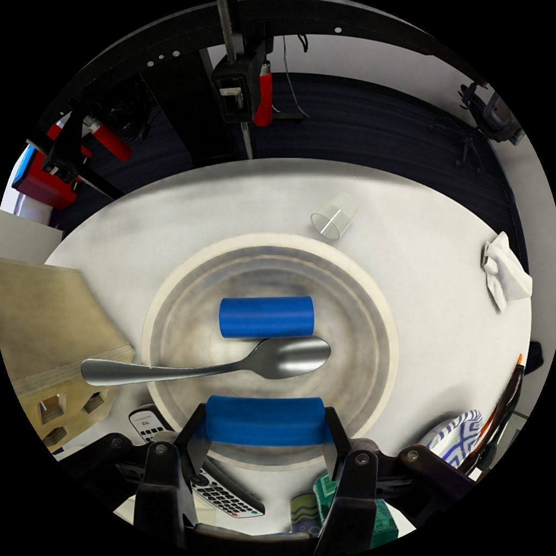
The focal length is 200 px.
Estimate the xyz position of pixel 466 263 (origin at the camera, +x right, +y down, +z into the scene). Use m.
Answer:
(0.222, -0.017, 0.158)

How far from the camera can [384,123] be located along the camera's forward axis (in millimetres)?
984

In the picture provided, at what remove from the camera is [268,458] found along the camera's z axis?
0.094 m

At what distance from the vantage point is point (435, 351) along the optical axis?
151 millimetres

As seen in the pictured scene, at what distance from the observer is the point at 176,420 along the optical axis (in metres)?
0.092

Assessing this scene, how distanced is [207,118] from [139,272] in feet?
0.691

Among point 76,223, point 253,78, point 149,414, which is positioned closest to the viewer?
point 253,78

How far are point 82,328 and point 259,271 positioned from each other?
17.0 cm

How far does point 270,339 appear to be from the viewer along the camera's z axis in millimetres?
134

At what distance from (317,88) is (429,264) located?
5.550 feet

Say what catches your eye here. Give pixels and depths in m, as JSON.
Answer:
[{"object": "clear cylinder", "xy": [337, 208], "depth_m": 0.133}, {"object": "remote control", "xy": [235, 497], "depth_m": 0.117}, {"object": "silver spoon", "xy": [311, 349], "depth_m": 0.143}, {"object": "crumpled white napkin", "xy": [496, 258], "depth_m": 0.143}, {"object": "blue cylinder", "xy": [246, 415], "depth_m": 0.078}]

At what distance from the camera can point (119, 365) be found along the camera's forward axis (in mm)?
84

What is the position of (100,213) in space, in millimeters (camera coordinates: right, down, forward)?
(-217, -79, 164)

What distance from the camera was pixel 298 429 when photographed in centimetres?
7.4

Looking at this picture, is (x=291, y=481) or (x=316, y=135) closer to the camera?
(x=291, y=481)

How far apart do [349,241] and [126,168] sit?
1.600m

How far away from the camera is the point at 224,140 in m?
0.240

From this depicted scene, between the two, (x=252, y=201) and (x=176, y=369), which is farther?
(x=252, y=201)
